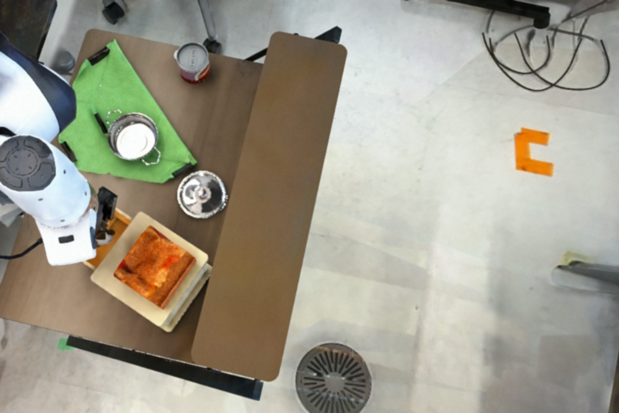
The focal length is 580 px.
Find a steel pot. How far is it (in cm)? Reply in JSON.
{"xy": [134, 129], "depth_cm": 117.7}
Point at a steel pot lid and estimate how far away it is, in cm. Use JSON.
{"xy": [203, 196], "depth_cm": 113.6}
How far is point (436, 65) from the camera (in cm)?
200.2
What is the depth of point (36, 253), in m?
1.119
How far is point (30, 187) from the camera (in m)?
0.681
